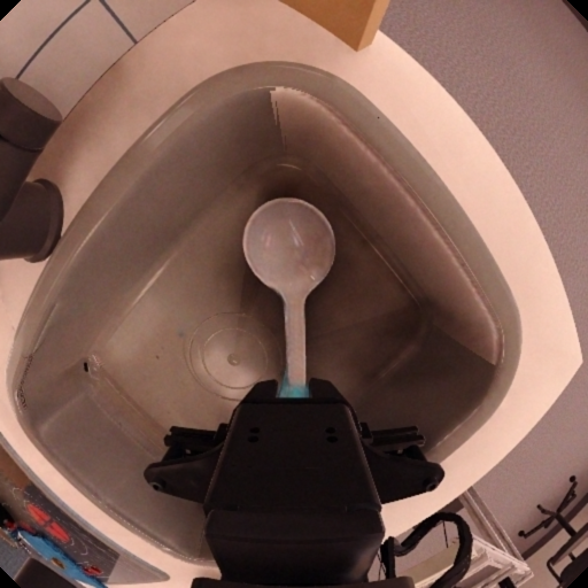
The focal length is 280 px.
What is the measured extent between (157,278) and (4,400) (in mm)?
142

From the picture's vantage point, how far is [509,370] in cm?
8.9

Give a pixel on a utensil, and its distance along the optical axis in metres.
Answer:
(298, 256), 0.125 metres

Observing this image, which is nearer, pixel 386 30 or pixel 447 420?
pixel 447 420

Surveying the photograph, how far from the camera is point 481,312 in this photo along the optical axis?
9.3 centimetres

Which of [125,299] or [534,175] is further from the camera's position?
[534,175]

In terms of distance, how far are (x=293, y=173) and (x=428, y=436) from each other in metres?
0.147

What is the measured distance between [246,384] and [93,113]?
0.163 meters

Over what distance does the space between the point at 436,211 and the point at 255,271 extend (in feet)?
0.252

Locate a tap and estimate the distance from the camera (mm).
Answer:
[32, 124], 40 mm

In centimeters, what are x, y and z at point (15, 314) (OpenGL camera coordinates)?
(-14.0, -1.0, -8.8)

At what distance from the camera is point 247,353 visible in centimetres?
15.6

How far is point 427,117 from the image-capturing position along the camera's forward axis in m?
0.079

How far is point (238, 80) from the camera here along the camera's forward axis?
72mm

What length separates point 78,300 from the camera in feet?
0.332

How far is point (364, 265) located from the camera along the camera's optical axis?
14.9cm

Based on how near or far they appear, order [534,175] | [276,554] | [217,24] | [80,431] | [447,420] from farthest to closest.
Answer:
[534,175]
[80,431]
[447,420]
[217,24]
[276,554]

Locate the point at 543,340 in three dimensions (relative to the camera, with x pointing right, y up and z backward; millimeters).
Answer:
(121, -22, -94)

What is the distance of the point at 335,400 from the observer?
66 millimetres
